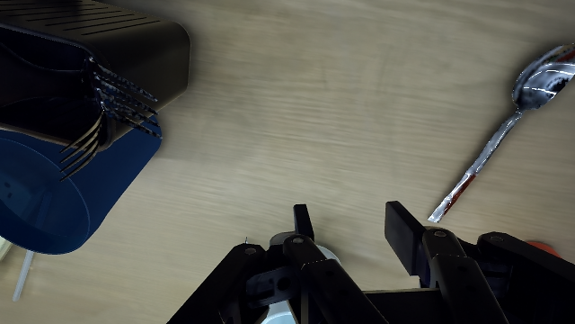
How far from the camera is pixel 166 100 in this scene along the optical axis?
0.23m

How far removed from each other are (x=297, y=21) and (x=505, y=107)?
6.86 inches

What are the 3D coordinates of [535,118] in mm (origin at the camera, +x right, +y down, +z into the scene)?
(194, -34, 246)

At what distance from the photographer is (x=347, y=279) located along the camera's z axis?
0.09m

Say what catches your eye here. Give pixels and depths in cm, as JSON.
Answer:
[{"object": "fork", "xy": [94, 79], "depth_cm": 14.3}, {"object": "clear straw", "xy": [22, 274], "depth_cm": 41.1}, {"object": "silver spoon", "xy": [539, 72], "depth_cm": 22.8}]

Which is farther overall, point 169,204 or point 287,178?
point 169,204

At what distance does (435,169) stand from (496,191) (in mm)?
59

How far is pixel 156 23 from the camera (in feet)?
0.72

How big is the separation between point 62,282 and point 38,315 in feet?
0.34

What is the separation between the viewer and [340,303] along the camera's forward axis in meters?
0.08

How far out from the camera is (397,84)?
247 mm

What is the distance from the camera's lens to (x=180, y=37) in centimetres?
23.2

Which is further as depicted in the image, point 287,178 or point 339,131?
point 287,178

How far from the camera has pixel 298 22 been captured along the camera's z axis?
0.24 metres

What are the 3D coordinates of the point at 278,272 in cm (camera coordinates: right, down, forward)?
(-0.3, 4.1, 11.6)

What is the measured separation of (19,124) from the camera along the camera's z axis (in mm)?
180

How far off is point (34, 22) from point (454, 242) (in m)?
0.22
